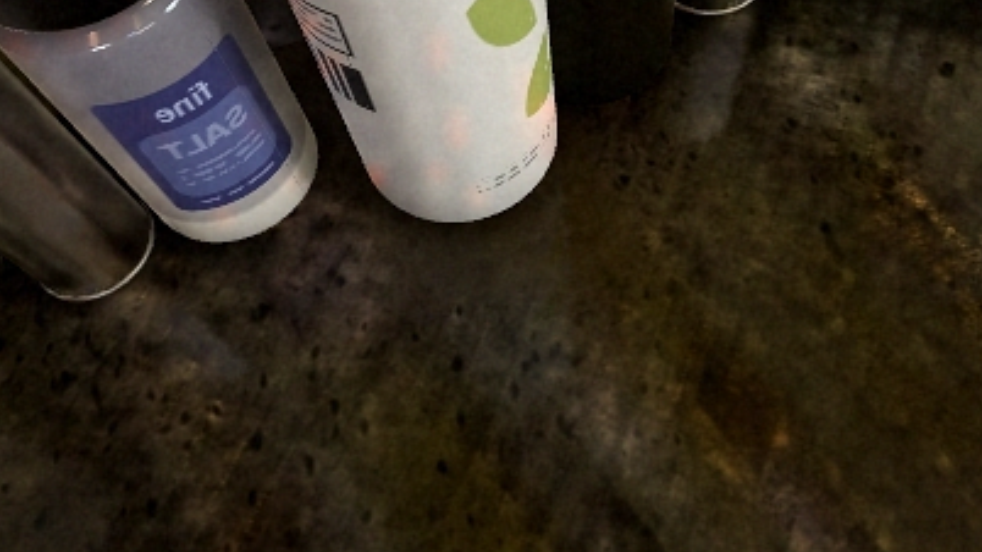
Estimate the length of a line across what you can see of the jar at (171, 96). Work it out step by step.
Real span ≈ 4.2 cm
Endpoints: (90, 141), (266, 44)
Span in pixels = sqrt((266 - 90)^2 + (141 - 44)^2) = 201 px
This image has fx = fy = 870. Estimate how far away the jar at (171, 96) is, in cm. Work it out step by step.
Distance = focal length * real span / span in pixels = 870 * 4.2 / 201 = 18.2 cm
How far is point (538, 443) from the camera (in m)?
0.19
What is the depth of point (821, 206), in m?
0.22
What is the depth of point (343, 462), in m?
0.19
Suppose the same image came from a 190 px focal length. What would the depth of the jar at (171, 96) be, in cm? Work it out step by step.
Distance = focal length * real span / span in pixels = 190 * 4.2 / 201 = 4.0 cm
